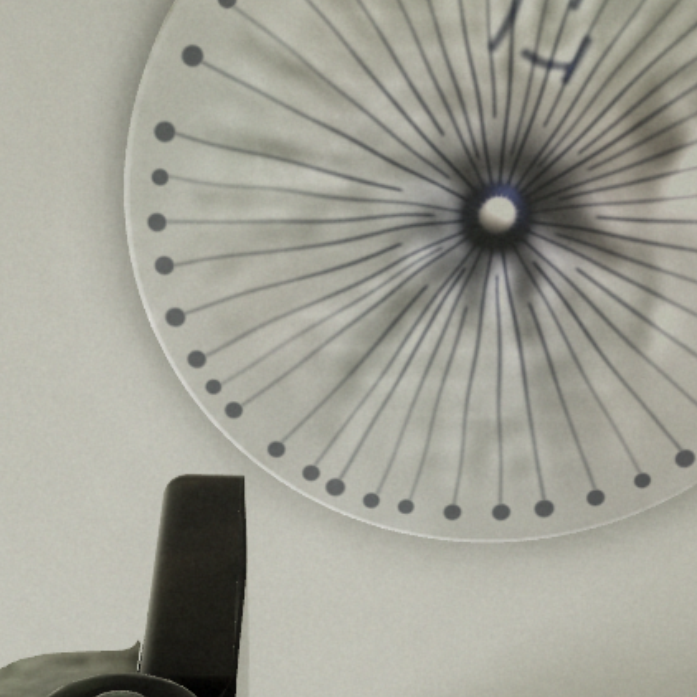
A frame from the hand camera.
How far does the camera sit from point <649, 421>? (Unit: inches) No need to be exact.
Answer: ~11 inches
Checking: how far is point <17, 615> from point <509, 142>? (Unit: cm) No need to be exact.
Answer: ~11 centimetres
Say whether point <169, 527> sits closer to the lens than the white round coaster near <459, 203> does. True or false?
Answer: true
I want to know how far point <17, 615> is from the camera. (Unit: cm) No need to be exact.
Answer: ~29 centimetres
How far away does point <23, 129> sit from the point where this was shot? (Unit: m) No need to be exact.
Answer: ~0.26 metres
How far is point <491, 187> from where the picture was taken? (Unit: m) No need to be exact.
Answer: ~0.25 metres
